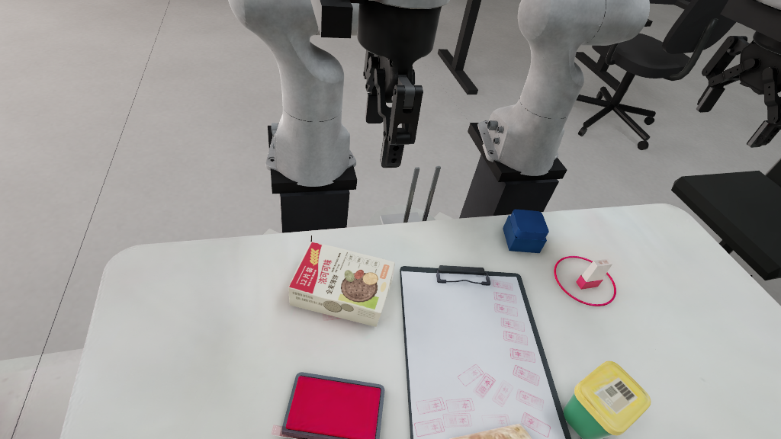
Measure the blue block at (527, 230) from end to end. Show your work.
True size: about 9.4 cm
Edges: (502, 229), (548, 232)
Size in pixels = sqrt((548 - 502)^2 + (232 - 229)^2) = 46 px
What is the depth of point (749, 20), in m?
0.507
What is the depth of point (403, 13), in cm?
37.1
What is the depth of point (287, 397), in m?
0.590
